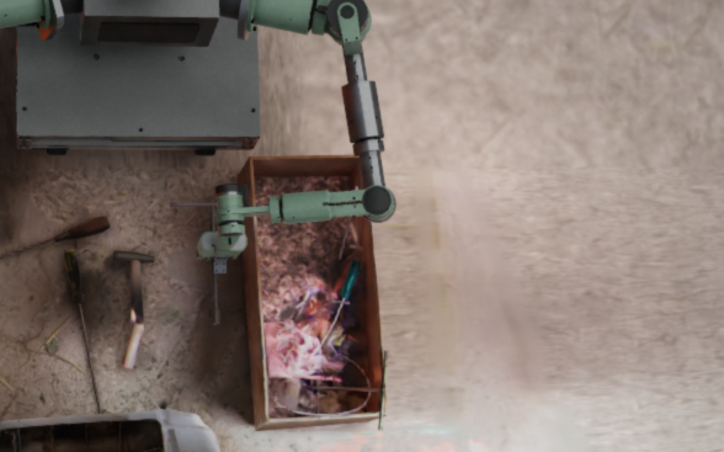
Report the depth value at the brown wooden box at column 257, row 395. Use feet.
14.4 feet.
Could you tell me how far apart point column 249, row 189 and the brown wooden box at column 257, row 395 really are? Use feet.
1.6 feet.
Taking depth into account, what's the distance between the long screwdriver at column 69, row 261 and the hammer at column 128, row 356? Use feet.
0.9 feet.
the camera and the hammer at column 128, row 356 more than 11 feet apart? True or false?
True.
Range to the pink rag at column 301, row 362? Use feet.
14.4 feet.
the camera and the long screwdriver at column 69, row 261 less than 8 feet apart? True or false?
False.
